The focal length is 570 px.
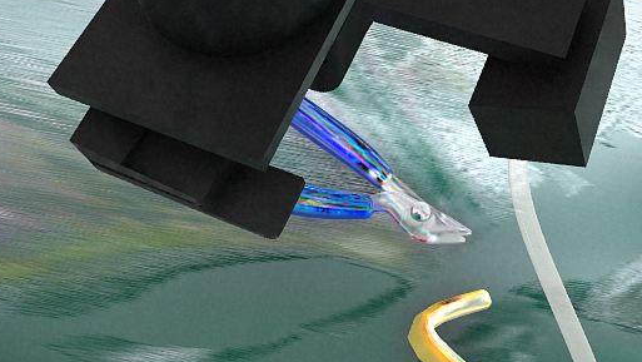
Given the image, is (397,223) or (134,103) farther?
(397,223)

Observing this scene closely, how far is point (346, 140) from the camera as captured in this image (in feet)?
0.831

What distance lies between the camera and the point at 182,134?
14.4 centimetres

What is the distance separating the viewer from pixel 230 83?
5.80 inches

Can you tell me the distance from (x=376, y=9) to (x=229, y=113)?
0.044m

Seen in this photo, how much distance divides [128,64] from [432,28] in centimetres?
8.0

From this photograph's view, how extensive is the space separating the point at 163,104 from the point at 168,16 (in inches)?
0.85

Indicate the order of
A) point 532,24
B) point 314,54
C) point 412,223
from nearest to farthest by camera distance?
point 532,24 → point 314,54 → point 412,223

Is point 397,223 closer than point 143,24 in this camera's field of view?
No

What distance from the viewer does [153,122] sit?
145mm

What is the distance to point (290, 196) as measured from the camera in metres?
0.164

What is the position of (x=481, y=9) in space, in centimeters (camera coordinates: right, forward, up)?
(3.7, 13.2, 3.9)

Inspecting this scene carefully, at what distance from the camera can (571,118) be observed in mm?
123

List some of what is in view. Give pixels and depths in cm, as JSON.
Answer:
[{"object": "blue side cutters", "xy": [422, 214], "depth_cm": 24.3}]

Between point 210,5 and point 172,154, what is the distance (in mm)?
50

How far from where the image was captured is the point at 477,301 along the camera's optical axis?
23.0 centimetres

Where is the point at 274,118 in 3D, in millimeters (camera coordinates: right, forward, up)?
(-12, 142, 16)

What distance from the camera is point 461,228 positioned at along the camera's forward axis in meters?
0.247
